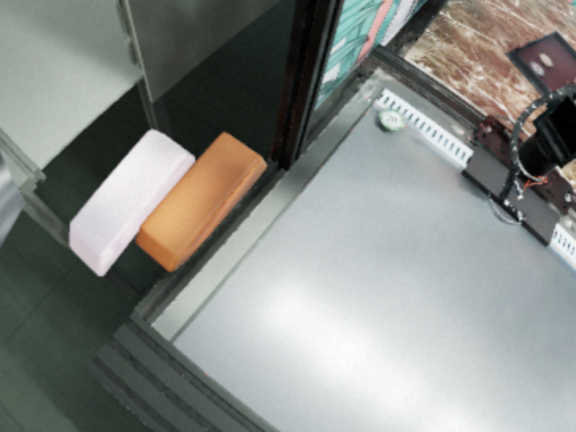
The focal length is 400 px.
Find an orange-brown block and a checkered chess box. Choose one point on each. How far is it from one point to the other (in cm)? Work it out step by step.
Orange-brown block: at (224, 161), depth ~ 46.0 cm
Checkered chess box: at (568, 59), depth ~ 64.2 cm
Offset in the image plane ~ 81.2 cm
Depth offset = 64.2 - 46.0 = 18.2 cm
Straight-line distance = sqrt(offset in the image plane**2 + depth offset**2) = sqrt(81.2**2 + 18.2**2) = 83.2 cm
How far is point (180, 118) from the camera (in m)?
1.46
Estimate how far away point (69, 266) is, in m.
1.24
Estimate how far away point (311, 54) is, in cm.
32.5
